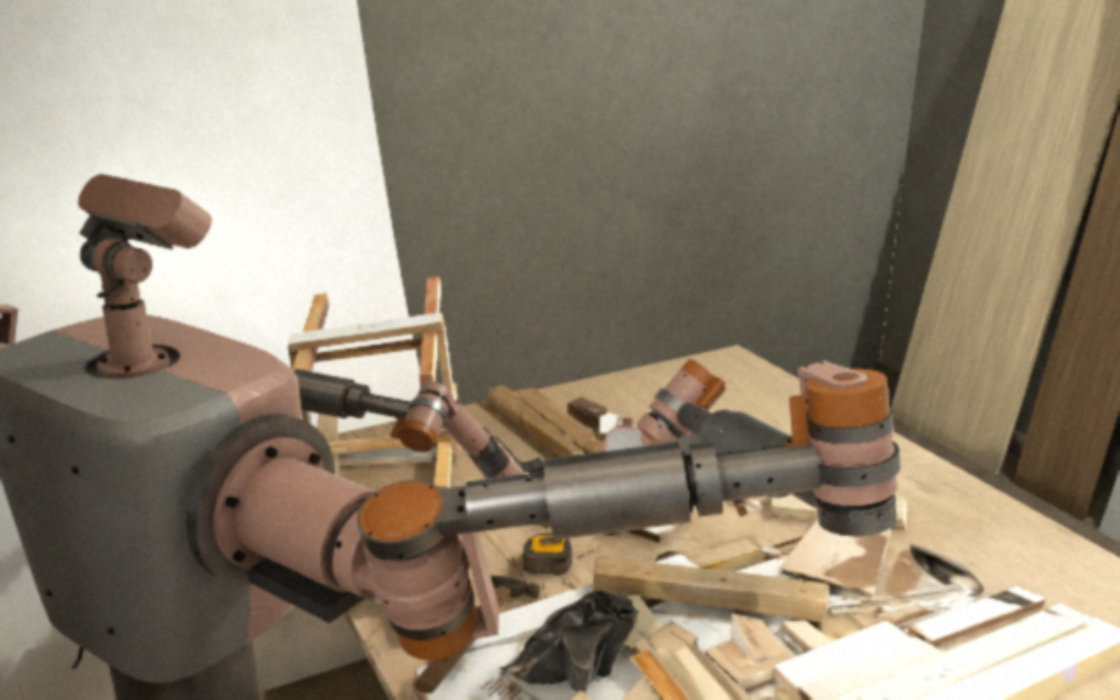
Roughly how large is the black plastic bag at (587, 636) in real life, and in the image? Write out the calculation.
Actual span ≈ 17.9 cm
Edge pixels: (542, 683), (626, 597)
Span in the image = √((626 − 542)² + (683 − 597)²) = 120 px
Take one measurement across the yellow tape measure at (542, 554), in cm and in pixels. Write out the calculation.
Actual span ≈ 8.3 cm
Edge pixels: (521, 554), (572, 554)
Span in the image = 572 − 521 = 51 px
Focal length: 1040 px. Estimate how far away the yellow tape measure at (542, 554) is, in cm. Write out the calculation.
Depth = focal length × actual span / span in the image = 1040 × 8.3 / 51 = 169.3 cm
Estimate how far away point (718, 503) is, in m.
0.820
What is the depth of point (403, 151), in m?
3.086
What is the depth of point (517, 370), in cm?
353.6
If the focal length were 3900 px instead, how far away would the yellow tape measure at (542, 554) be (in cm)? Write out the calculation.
Depth = focal length × actual span / span in the image = 3900 × 8.3 / 51 = 634.7 cm
